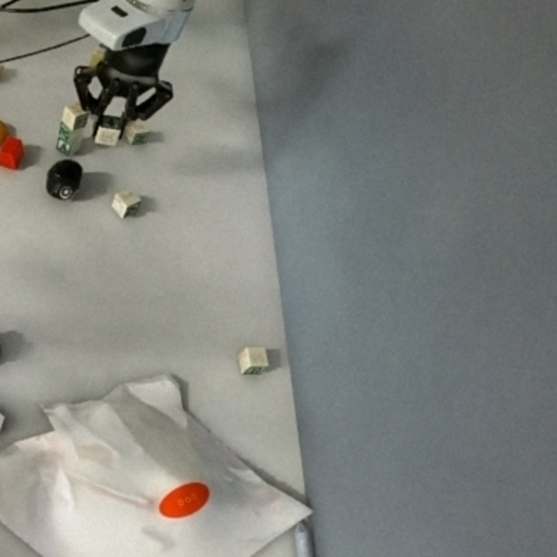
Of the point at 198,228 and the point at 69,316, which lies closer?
the point at 69,316

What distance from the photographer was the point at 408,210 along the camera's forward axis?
0.543 meters

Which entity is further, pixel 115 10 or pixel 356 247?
pixel 356 247

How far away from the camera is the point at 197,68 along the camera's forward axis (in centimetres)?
105.2

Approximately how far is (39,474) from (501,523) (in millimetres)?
476

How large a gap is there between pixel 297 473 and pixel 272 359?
176 millimetres

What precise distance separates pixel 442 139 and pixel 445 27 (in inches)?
6.34

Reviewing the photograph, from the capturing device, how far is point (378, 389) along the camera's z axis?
0.534 meters

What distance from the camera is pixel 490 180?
43.6 cm

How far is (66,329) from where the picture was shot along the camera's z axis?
58.6cm

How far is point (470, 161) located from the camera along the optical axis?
46.4 cm

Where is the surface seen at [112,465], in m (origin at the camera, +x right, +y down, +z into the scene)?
(-0.178, 0.199, 0.463)

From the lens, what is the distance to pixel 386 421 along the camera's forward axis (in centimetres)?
51.0

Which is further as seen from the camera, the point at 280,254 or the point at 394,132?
the point at 280,254

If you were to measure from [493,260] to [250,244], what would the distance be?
47.8 centimetres

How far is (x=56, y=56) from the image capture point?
854mm

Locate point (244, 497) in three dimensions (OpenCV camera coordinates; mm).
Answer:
(-42, 272, 551)
